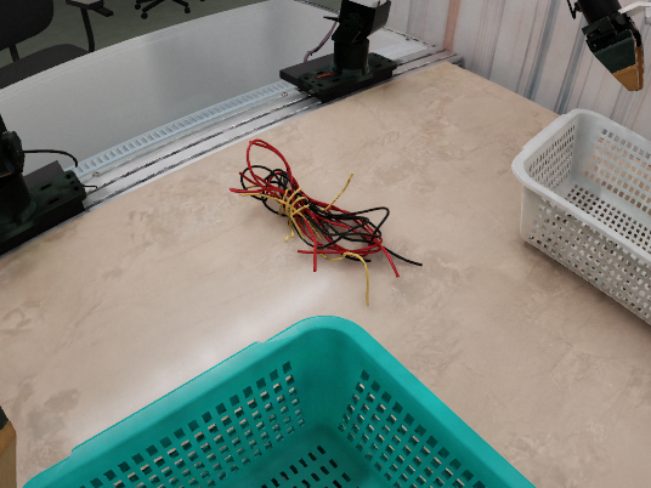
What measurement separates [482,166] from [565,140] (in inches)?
5.18

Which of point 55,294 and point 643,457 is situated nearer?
point 643,457

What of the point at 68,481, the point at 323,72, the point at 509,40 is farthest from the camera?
the point at 509,40

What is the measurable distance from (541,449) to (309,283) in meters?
0.28

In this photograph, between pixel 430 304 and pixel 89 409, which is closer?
pixel 89 409

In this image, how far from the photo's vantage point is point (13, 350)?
1.354 ft

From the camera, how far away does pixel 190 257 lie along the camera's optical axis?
0.52 meters

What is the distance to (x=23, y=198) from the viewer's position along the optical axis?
0.50 metres

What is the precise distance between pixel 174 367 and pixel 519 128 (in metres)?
0.66

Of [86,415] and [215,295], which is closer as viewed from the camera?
[86,415]

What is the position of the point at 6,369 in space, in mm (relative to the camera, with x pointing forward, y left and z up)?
(395, 323, -129)

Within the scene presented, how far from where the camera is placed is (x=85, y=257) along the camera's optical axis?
510 mm

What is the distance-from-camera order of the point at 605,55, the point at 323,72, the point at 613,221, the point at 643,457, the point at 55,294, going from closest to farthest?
the point at 643,457
the point at 55,294
the point at 605,55
the point at 613,221
the point at 323,72

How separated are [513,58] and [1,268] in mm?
982

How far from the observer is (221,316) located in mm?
463

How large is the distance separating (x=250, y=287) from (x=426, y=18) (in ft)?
2.72

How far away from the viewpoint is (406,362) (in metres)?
0.43

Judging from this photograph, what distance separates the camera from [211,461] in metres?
0.30

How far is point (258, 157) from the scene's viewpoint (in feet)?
2.17

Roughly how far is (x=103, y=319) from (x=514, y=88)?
89.3 centimetres

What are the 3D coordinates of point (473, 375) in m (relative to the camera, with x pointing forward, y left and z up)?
(0.422, -0.140, -0.124)

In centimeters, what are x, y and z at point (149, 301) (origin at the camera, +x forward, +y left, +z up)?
(47.1, 18.3, -6.1)

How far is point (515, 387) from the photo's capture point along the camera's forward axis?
412 mm
